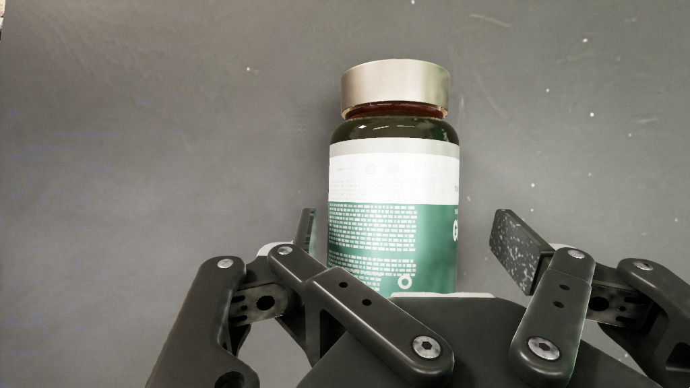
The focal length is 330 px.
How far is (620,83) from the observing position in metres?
0.201

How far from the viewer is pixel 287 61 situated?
0.648 ft

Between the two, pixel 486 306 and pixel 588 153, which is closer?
pixel 486 306

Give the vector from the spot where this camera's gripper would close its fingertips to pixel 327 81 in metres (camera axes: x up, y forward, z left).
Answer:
(0.078, 0.027, 0.039)

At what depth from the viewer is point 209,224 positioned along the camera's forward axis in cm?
19.6

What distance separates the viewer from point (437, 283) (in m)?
0.138

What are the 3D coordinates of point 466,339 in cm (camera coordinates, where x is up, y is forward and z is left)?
(-3.6, 8.2, -3.0)

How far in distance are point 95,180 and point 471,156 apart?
22.3 centimetres

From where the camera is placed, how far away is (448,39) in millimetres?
200

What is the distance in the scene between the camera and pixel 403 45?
0.199m

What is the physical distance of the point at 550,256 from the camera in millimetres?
122

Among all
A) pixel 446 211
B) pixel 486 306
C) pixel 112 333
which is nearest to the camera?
pixel 486 306

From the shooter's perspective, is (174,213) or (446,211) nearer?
(446,211)

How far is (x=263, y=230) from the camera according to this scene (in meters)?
0.196

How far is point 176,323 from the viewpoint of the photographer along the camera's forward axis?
8.2 centimetres

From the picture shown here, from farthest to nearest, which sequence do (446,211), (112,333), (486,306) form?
(112,333) → (446,211) → (486,306)

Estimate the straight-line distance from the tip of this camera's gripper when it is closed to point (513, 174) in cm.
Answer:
8.1

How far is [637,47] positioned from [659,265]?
0.164m

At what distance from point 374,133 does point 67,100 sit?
0.187m

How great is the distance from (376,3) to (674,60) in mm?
185

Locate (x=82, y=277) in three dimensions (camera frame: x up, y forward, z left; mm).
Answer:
(-49, 194, 154)

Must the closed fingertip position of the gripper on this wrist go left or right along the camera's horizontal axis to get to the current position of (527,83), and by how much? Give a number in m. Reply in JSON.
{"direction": "right", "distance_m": 0.082}

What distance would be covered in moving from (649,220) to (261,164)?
237 millimetres

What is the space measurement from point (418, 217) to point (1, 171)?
23.9cm

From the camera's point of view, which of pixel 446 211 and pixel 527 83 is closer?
pixel 446 211

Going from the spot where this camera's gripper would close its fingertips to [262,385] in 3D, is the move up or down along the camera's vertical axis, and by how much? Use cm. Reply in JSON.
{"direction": "down", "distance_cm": 10.3}

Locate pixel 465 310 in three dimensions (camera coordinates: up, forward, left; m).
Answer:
(-0.032, 0.091, -0.033)
